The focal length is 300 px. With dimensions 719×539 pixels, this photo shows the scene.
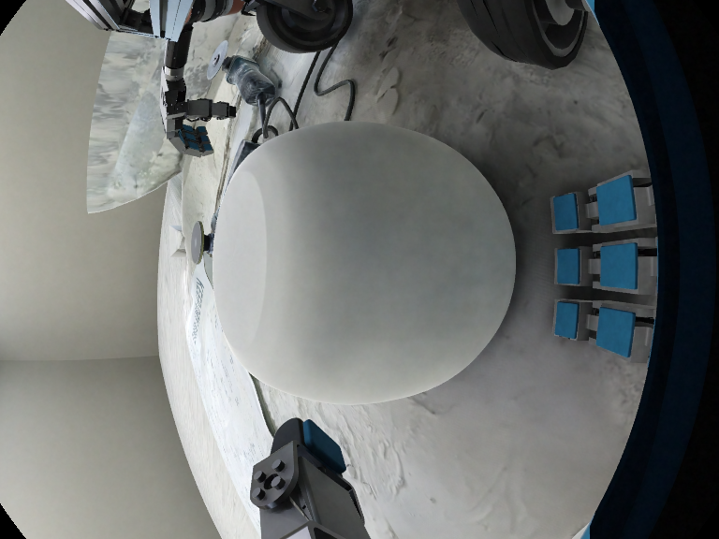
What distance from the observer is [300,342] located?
0.437 ft

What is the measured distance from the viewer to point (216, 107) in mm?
482

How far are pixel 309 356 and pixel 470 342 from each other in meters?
0.096

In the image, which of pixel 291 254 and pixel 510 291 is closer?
pixel 291 254

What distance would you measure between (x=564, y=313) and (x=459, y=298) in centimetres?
7.9

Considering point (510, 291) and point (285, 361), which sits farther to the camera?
point (510, 291)

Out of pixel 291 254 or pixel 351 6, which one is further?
pixel 351 6

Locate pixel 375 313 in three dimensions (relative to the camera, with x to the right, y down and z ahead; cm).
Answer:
(0.7, 2.0, 13.2)

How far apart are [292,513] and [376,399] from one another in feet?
0.390

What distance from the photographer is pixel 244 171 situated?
164 millimetres

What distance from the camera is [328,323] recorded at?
0.129 meters

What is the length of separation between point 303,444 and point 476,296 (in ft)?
0.380

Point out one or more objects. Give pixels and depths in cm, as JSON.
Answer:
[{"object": "white rounded container", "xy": [428, 261], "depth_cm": 13.6}]

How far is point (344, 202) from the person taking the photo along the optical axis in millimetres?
129

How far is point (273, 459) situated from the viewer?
0.079m

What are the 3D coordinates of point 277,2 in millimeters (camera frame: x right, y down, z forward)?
(-102, -333, 252)

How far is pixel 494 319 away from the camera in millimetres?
176

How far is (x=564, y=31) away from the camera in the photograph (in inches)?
5.21
